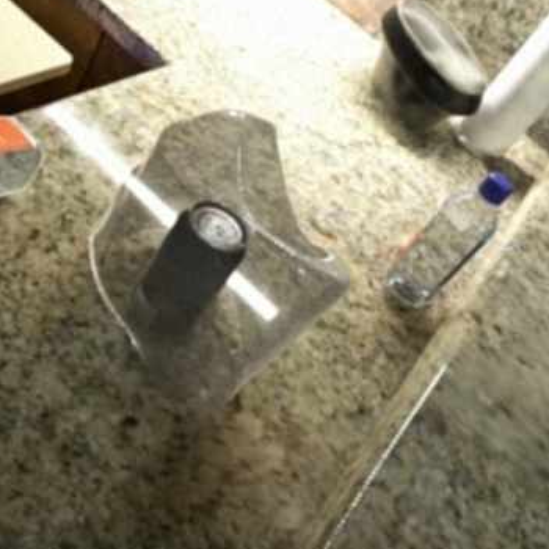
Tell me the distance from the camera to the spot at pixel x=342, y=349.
Depth: 0.803m.
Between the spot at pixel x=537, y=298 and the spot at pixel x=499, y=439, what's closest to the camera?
The closer one is the spot at pixel x=499, y=439.
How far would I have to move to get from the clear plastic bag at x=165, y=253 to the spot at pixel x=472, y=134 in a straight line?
It comes to 0.814m.
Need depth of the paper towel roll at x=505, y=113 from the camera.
Its depth is about 1.219m.
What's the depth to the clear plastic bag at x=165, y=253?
Around 0.592m.
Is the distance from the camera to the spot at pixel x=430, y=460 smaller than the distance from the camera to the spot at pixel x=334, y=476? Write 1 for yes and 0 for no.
1
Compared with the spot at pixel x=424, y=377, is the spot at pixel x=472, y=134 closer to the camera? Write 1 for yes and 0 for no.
0
